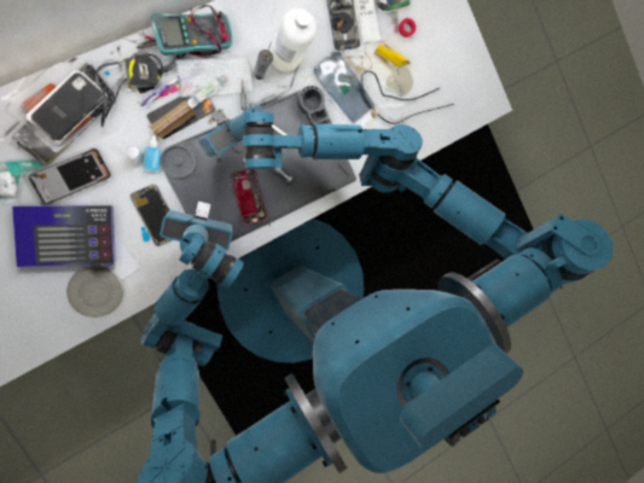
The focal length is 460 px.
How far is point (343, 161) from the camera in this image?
4.138 ft

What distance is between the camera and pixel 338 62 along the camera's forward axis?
1.239 m

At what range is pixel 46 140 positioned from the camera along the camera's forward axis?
3.526ft

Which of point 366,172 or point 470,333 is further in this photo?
point 366,172

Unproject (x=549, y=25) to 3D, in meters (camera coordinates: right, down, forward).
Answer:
(1.142, -1.084, 2.272)

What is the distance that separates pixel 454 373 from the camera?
551 mm

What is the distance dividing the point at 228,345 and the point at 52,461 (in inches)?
31.16

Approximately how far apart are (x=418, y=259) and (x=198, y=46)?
1394 mm

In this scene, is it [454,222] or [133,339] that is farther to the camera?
[133,339]

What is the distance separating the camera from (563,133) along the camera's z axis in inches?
91.36

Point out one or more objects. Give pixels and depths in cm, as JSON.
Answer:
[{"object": "antistatic bag", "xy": [343, 89], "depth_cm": 124.3}, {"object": "purple box", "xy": [87, 223], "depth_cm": 108.4}, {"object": "teal multimeter", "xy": [202, 34], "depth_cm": 111.1}]

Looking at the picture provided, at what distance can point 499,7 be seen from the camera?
7.213 feet

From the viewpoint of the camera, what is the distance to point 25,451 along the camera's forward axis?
1.774m

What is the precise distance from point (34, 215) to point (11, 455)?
48.95 inches

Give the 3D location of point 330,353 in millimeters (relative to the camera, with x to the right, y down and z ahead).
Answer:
(14, 182, 742)

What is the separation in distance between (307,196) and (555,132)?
5.532 ft

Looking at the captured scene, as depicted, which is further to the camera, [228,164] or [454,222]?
[228,164]

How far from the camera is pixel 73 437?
181.3 centimetres
